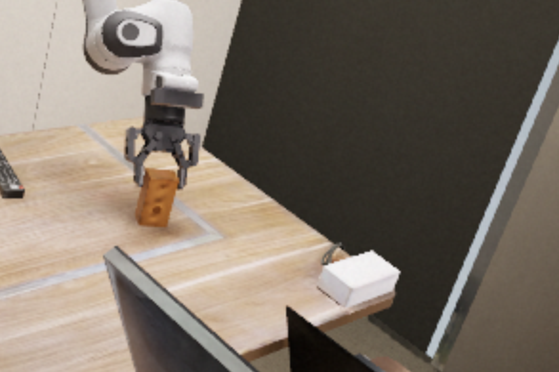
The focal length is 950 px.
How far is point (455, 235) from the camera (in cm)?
297.6
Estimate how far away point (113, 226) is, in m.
1.702
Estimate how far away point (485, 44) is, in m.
2.821
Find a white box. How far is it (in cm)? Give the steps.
Position in the image: (376, 275)
Edges: (351, 257), (365, 301)
Apparent size = √((365 - 351)² + (301 - 257)²) = 46 px
True size ≈ 8.0 cm
Distance from the camera = focal length · true size / apparent size = 950 · 8.0 / 46 = 165.2 cm
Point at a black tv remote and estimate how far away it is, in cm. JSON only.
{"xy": [4, 186], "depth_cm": 170.0}
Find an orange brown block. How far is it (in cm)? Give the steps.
Position in the image: (161, 197)
Edges: (149, 226), (163, 169)
Apparent size = √((163 - 149)² + (226 - 169)²) = 59 px
True size ≈ 10.9 cm
Distance from the camera = focal length · true size / apparent size = 950 · 10.9 / 59 = 175.5 cm
